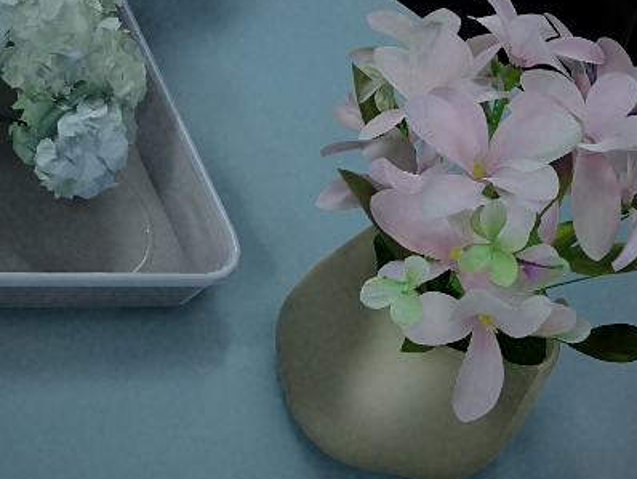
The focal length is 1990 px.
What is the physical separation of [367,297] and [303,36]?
0.343 metres

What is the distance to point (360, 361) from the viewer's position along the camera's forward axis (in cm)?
85.9

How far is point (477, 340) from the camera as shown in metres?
0.798

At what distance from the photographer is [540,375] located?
2.876 feet

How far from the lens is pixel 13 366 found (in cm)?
82.5

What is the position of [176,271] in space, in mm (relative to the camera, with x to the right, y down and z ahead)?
(-65, 15, 907)

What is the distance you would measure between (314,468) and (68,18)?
0.225 metres

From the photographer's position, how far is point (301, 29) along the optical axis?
1.100 m

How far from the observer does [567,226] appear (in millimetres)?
880

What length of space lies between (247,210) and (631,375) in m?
0.234

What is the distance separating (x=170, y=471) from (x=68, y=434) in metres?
0.048

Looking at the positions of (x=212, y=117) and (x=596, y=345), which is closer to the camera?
(x=596, y=345)

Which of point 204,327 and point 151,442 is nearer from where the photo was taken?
point 151,442

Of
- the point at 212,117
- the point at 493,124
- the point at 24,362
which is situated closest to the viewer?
the point at 24,362

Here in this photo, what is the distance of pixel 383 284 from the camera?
2.562ft

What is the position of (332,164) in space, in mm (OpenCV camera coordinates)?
(7, -39, 1035)

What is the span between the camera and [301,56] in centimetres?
108.3
